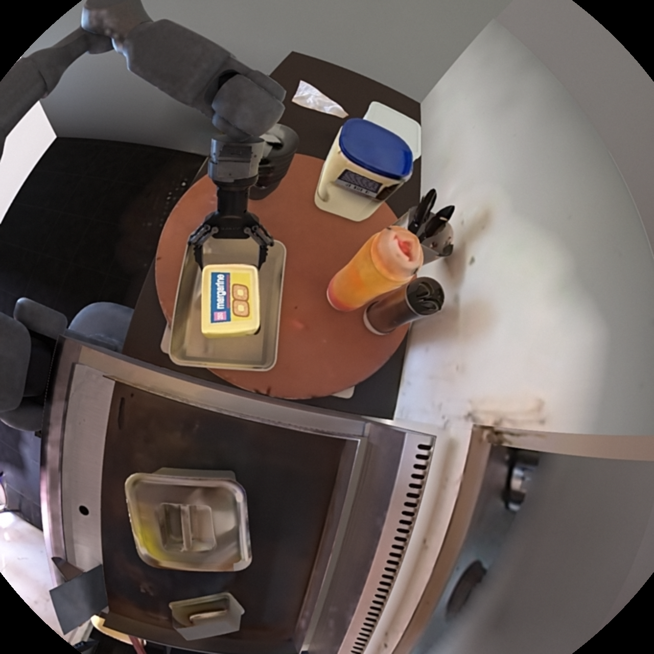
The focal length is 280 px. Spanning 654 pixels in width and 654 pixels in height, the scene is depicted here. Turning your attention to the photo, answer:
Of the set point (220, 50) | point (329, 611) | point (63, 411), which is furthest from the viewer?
point (329, 611)

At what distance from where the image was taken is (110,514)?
1.029ft

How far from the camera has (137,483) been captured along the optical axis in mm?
264

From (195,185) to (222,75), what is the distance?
0.331m

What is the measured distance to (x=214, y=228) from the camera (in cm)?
39.7

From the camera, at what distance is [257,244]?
0.525m

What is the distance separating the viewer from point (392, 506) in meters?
0.349

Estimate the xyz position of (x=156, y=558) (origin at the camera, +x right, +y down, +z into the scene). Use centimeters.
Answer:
(-24.0, 32.4, 24.7)

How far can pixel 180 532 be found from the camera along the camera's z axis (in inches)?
10.89

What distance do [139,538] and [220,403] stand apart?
25.1cm

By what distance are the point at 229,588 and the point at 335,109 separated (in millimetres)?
1303

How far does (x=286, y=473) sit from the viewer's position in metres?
0.434

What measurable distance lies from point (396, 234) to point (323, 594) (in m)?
0.664

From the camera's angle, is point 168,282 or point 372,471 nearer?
point 372,471

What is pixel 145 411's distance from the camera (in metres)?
0.380

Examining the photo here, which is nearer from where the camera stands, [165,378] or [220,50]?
[220,50]

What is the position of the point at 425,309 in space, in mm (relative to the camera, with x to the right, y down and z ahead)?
(174, -31, 474)
